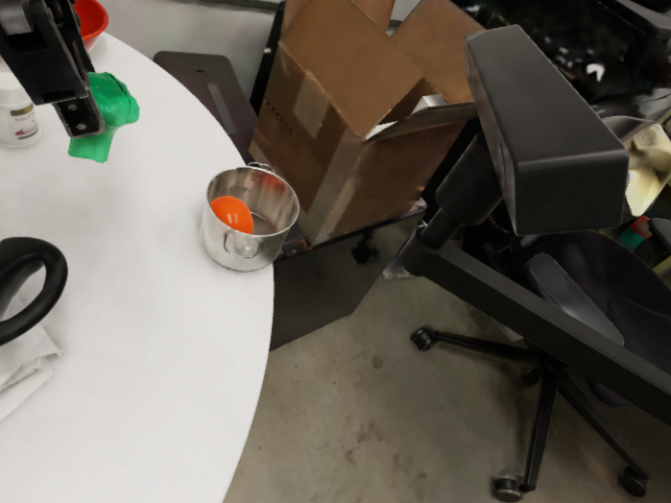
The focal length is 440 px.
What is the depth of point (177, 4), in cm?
120.7
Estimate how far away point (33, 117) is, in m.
0.460
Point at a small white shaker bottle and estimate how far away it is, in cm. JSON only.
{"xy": [9, 110], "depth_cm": 43.5}
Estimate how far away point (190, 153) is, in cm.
55.0
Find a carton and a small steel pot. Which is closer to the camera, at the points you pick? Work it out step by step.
Carton: at (376, 137), depth: about 62.0 cm
Small steel pot: at (267, 214), depth: about 51.2 cm
Depths: 51.2 < 62.0
Closer to the camera: small steel pot
